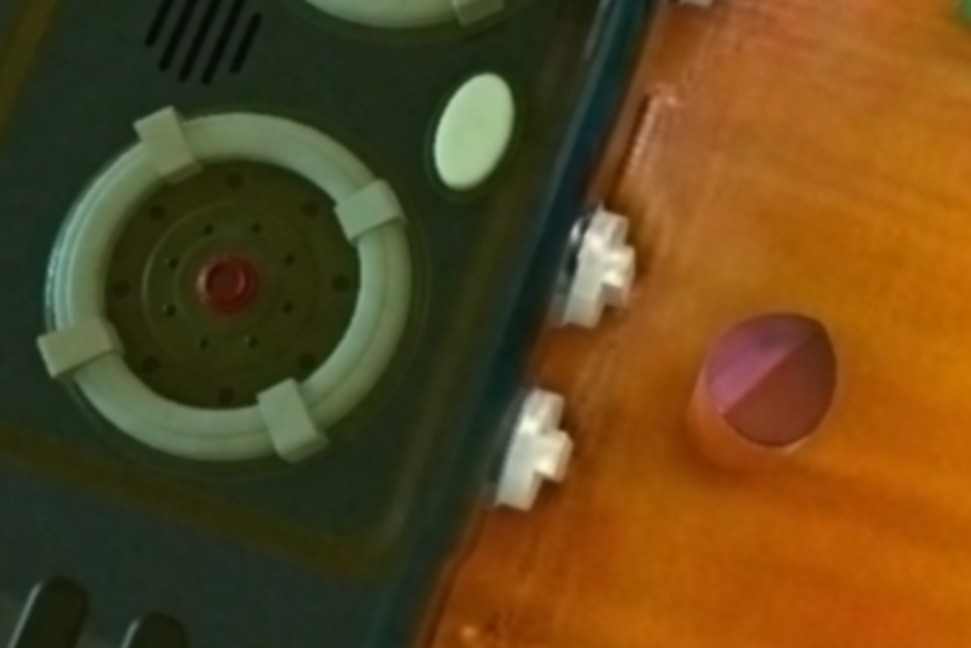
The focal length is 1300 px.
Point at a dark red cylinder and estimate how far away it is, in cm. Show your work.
Position in the image: (795, 368)
Endpoints: (701, 373), (827, 415)
Size in the image = √((827 − 701)² + (415 − 373)²) = 133 px
Real size ≈ 2.8 cm
Distance from the camera = focal length × real size / size in the image = 1300 × 2.8 / 133 = 27.4 cm
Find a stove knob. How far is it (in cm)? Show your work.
Position in the image: (554, 454)
Endpoints: (524, 508), (558, 396)
Size in the image = √((558 − 524)² + (508 − 396)²) = 117 px
Real size ≈ 2.8 cm
Distance from the camera = focal length × real size / size in the image = 1300 × 2.8 / 117 = 31.1 cm
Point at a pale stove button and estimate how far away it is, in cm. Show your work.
Position in the image: (483, 109)
Endpoints: (448, 185), (502, 77)
Size in the image = √((502 − 448)² + (185 − 77)²) = 121 px
Real size ≈ 2.9 cm
Distance from the camera = focal length × real size / size in the image = 1300 × 2.9 / 121 = 31.2 cm
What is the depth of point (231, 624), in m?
0.28
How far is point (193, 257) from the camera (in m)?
0.30
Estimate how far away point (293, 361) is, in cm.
29.7
